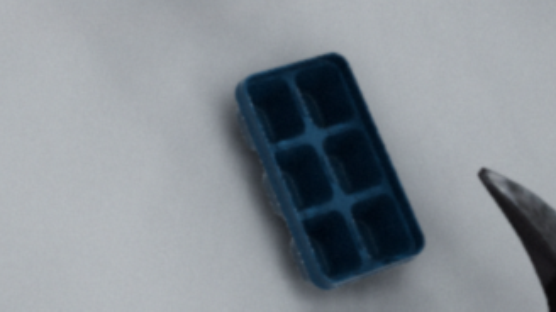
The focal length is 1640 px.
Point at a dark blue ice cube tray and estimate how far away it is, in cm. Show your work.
Pixel: (299, 138)
Edge pixels: (284, 66), (370, 276)
Size in pixels = sqrt((370 - 284)**2 + (276 - 66)**2) = 227 px
Physical size ~ 11.4 cm
Distance = focal length * physical size / size in pixels = 1640 * 11.4 / 227 = 82.4 cm
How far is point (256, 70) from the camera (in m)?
0.851
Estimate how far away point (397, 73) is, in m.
0.885
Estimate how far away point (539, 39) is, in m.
0.932
